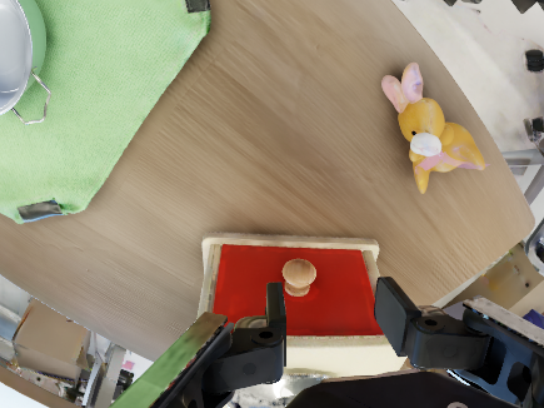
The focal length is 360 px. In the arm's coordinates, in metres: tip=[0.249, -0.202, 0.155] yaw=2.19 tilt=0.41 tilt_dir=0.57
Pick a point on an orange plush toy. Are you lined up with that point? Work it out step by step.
Orange plush toy: pixel (437, 153)
Going straight down, the gripper lands at: (307, 175)
Error right in the picture ~ 0.075 m
Error up in the picture ~ 0.043 m
Picture right, in the arm's axes = (cos(yaw), sin(yaw)) = (cos(2.19), sin(2.19)) = (-0.580, 0.814)
Picture up, in the arm's axes = (-sin(yaw), cos(yaw)) = (-0.814, -0.580)
Move = error right * picture right + error up * picture up = 0.075 * (-0.580, 0.814) + 0.043 * (-0.814, -0.580) = (-0.079, 0.036) m
Target = tip + move = (0.249, -0.202) + (-0.079, 0.036) = (0.170, -0.166) m
Distance to move = sqrt((-0.079)**2 + 0.036**2) = 0.087 m
Lined up (within 0.02 m)? 0.087 >= 0.02, so no
